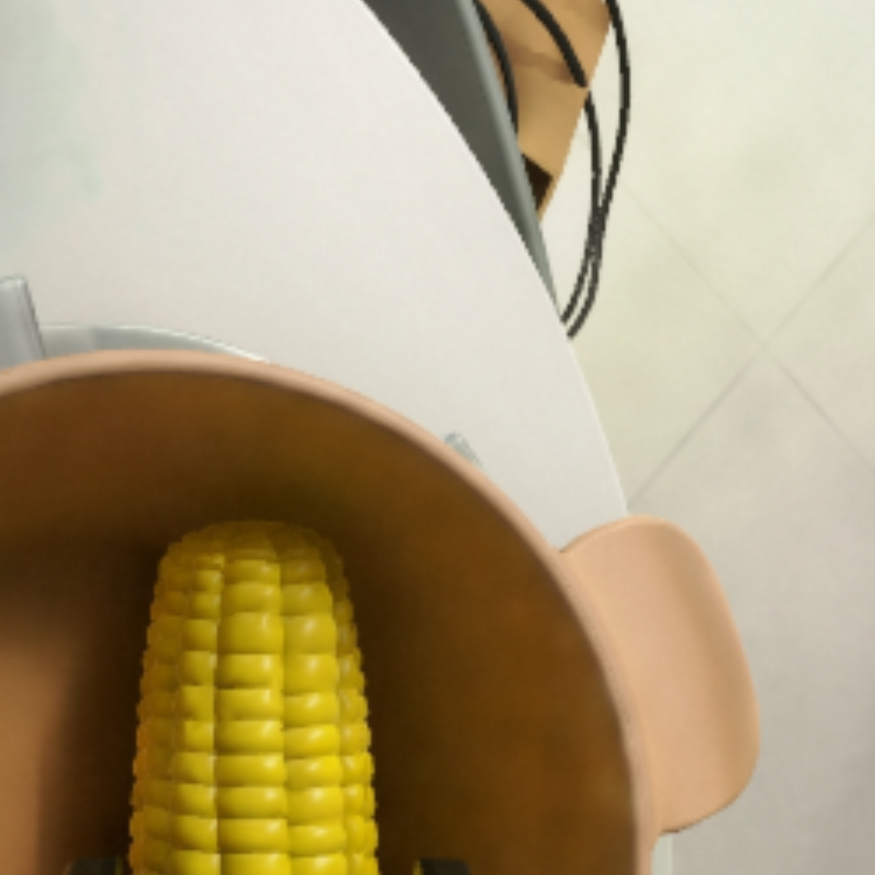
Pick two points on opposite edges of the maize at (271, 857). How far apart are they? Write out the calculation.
Real size ≈ 3.2 cm
Edges: (130, 857), (374, 857)
Size in pixels = 374 - 130 = 244 px
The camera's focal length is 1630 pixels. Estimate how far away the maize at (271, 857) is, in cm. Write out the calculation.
Depth = focal length · real size / size in pixels = 1630 · 3.2 / 244 = 21.4 cm
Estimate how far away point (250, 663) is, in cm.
20.1
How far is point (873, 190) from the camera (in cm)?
134.9
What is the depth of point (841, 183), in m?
1.34
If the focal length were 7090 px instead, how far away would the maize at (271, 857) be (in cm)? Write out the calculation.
Depth = focal length · real size / size in pixels = 7090 · 3.2 / 244 = 93.0 cm
